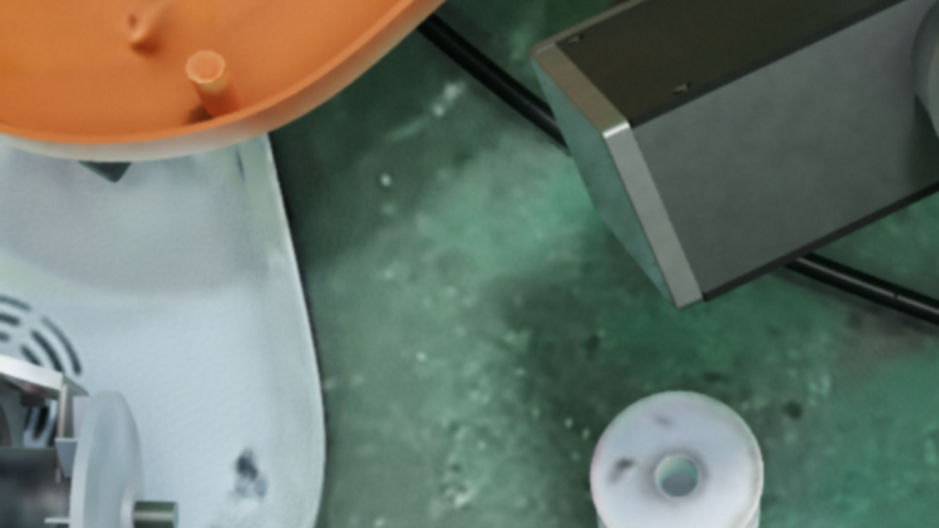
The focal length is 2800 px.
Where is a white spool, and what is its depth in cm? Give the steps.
Pixel: (643, 475)
Edges: (592, 491), (761, 491)
Size in pixels = 761 - 592 = 169 px
Actual size ≈ 4.0 cm
Distance = focal length * actual size / size in pixels = 2800 * 4.0 / 169 = 66.3 cm
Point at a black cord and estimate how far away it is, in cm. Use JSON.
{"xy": [874, 293], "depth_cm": 73.1}
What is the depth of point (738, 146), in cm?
56.3
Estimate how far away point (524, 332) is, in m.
0.738
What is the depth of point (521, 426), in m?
0.730
